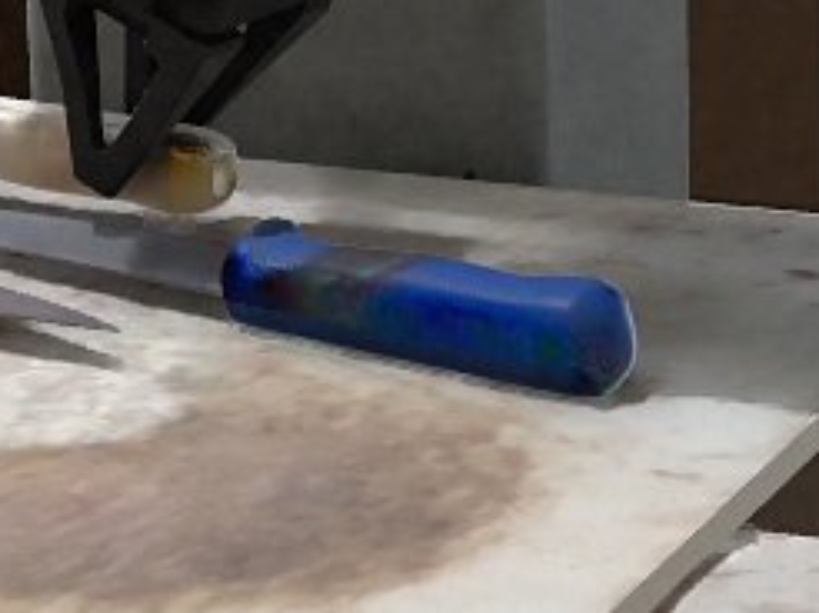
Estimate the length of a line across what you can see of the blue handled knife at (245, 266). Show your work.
Real size ≈ 2.8 cm
Opposite edges: (236, 322), (253, 226)
Apparent size = sqrt((253 - 236)^2 + (322 - 226)^2) = 97 px
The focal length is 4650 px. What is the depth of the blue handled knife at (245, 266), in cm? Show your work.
Distance = focal length * real size / apparent size = 4650 * 2.8 / 97 = 134.2 cm
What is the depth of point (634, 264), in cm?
137.6
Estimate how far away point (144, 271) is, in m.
1.339
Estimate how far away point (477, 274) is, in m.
1.270
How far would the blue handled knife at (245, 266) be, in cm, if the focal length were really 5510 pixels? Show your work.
Distance = focal length * real size / apparent size = 5510 * 2.8 / 97 = 159.1 cm
